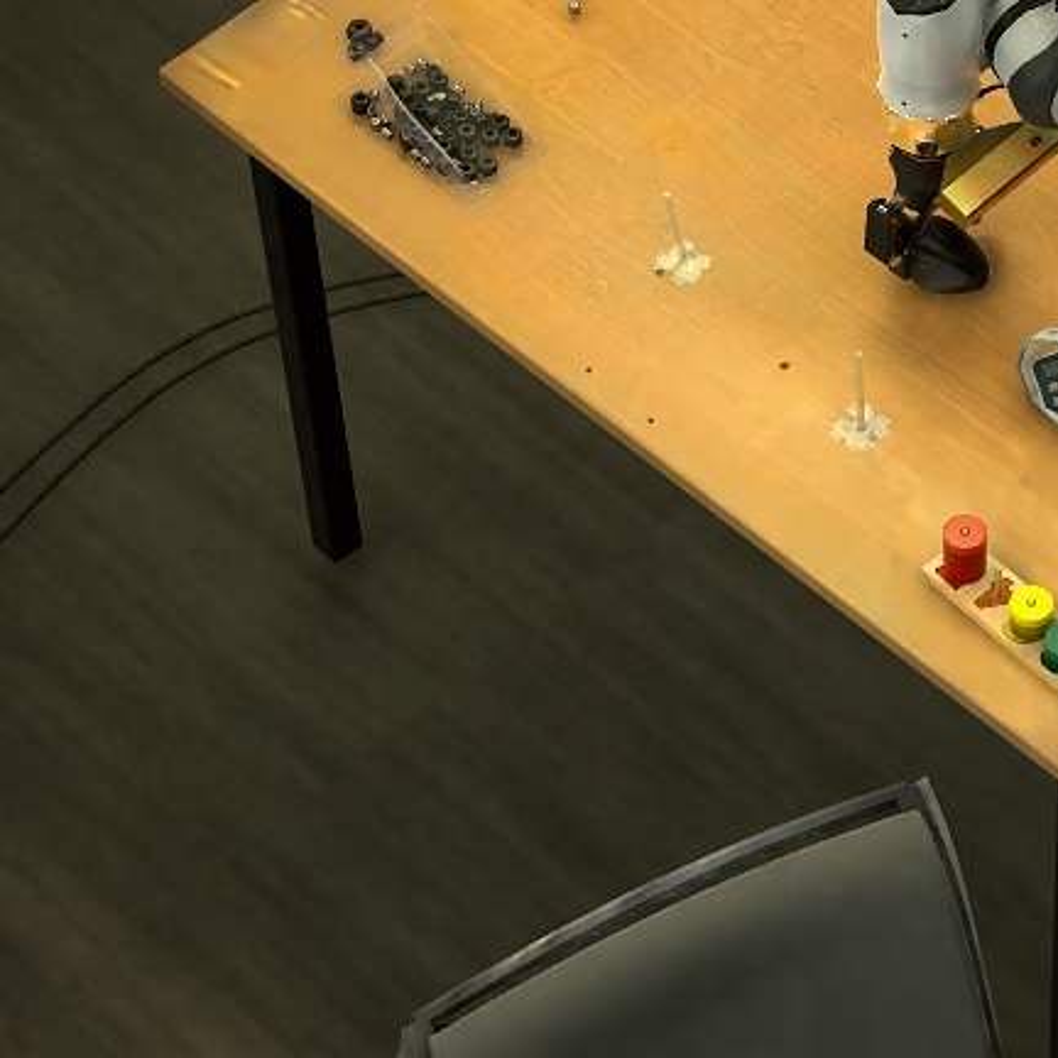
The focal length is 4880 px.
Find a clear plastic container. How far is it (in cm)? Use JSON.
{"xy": [442, 126], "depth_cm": 446.2}
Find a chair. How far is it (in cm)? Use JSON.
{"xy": [792, 941], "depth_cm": 370.8}
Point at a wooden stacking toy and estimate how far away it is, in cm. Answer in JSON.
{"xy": [993, 601], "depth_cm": 416.7}
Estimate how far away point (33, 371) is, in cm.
531.3
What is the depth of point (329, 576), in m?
5.137
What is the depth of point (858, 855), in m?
3.707
